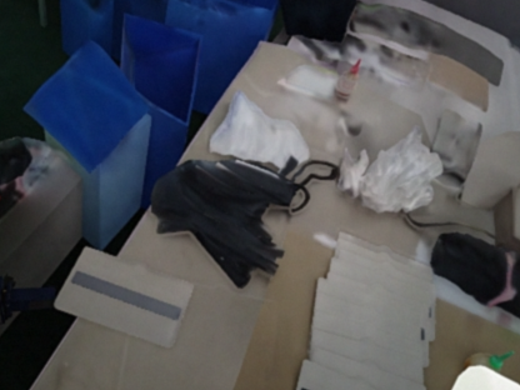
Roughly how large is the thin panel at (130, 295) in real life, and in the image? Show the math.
True span: about 27.9 cm
Edge pixels: (70, 274), (183, 314)
Apparent span = sqrt((183 - 70)^2 + (314 - 274)^2) = 120 px
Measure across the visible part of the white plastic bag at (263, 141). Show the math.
True span: about 28.0 cm
Edge pixels: (223, 120), (303, 162)
Apparent span = sqrt((303 - 223)^2 + (162 - 120)^2) = 90 px
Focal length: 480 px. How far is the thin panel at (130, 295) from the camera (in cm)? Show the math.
Distance = focal length * true span / apparent span = 480 * 27.9 / 120 = 111.6 cm
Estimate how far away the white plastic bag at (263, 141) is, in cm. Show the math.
Distance = focal length * true span / apparent span = 480 * 28.0 / 90 = 149.3 cm
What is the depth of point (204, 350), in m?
1.07
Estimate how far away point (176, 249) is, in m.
1.22
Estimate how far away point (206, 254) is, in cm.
122.7
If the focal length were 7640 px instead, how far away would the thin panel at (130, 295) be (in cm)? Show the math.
Distance = focal length * true span / apparent span = 7640 * 27.9 / 120 = 1776.3 cm
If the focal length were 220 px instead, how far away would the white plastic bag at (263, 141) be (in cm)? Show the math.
Distance = focal length * true span / apparent span = 220 * 28.0 / 90 = 68.4 cm
